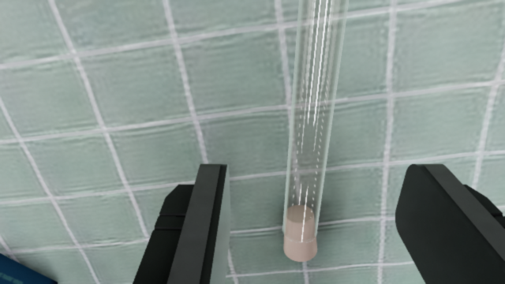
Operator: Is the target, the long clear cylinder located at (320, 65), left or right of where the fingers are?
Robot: Right
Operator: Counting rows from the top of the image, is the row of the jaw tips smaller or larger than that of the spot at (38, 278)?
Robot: Smaller
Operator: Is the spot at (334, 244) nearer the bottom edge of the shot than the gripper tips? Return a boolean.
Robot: True
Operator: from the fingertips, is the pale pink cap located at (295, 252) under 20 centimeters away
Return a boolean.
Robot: True
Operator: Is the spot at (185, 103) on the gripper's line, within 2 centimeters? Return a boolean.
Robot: False
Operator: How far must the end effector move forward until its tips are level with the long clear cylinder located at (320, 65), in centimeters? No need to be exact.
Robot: About 6 centimeters
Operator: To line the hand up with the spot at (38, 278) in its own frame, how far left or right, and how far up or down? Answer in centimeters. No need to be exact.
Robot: Left: 16 centimeters; down: 13 centimeters
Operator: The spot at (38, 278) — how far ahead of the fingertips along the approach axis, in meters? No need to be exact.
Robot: About 0.08 meters
